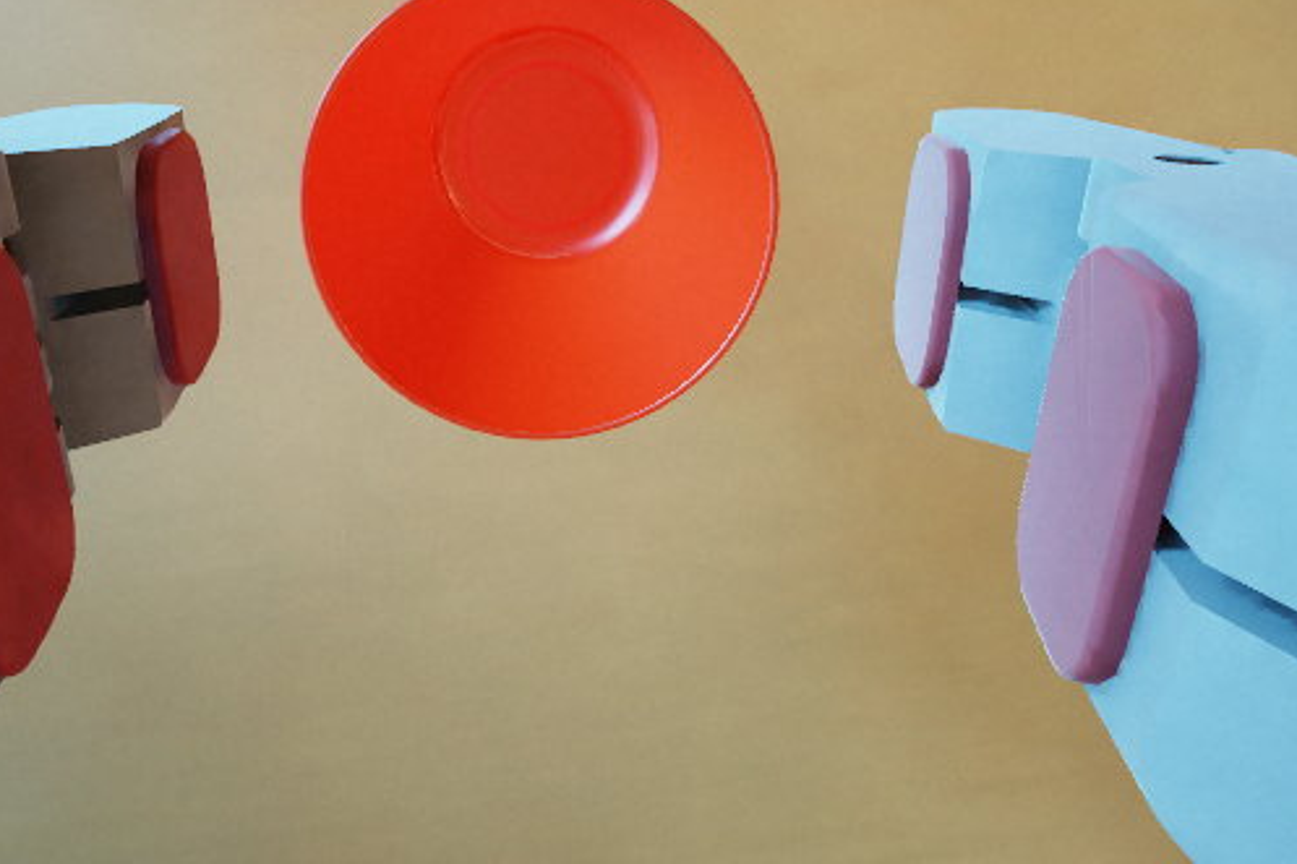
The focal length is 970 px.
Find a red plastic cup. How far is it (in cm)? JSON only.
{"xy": [617, 150], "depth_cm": 23.6}
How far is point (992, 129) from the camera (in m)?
0.123
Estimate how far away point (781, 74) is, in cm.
23.2
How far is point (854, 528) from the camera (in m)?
0.279
